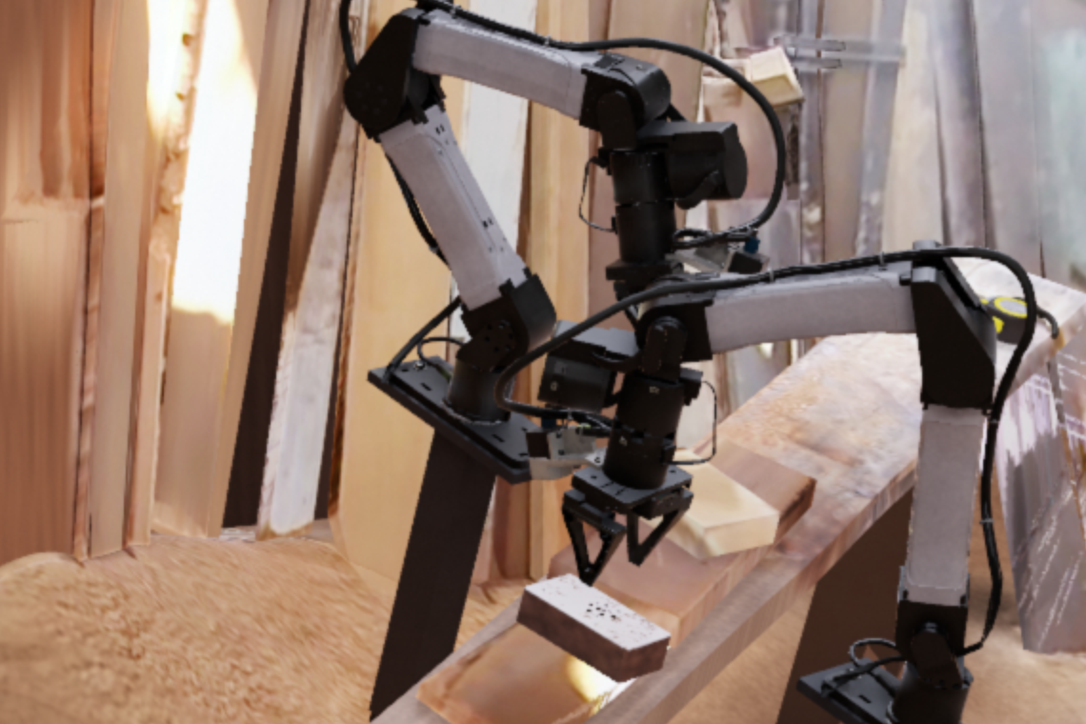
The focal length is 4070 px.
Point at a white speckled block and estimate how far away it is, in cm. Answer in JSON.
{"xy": [604, 622], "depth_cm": 366.4}
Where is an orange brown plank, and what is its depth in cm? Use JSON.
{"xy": [515, 723], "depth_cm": 355.0}
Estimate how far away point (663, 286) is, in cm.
349.2
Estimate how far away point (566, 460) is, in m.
3.640
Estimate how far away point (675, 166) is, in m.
3.843
